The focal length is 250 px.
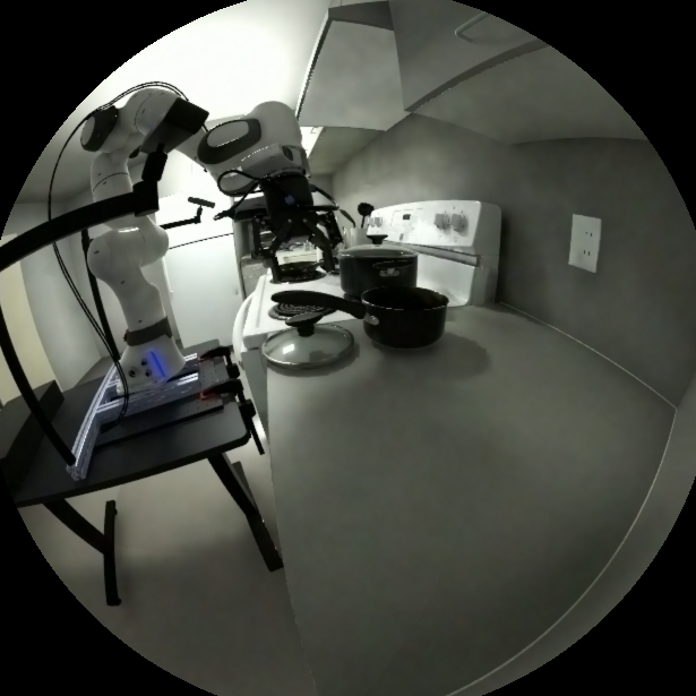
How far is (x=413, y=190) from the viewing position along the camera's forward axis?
0.915 metres

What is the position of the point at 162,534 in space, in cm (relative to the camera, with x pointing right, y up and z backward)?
(-91.1, -90.4, -75.4)

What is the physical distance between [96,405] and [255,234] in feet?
2.117

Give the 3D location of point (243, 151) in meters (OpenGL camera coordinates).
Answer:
(-0.161, 0.306, -0.286)

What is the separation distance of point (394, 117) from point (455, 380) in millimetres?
1160

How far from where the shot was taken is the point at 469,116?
322 millimetres

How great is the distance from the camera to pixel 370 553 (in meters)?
0.135

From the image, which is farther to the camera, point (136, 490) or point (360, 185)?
point (360, 185)

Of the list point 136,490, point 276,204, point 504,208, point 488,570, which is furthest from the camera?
point 136,490

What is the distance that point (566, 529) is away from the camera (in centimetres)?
11.2

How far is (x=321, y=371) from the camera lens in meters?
0.353

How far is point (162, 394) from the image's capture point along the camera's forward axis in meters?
0.509

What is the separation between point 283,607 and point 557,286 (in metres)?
1.335

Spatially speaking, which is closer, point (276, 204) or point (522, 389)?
point (522, 389)

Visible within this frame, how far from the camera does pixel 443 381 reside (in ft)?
1.036

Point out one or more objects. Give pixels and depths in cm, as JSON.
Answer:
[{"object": "black saucepan", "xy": [401, 318], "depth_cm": 36.1}, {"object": "glass lid", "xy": [331, 346], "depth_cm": 37.9}]

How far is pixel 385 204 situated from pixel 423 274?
2.172 feet

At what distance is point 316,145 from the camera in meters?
1.184
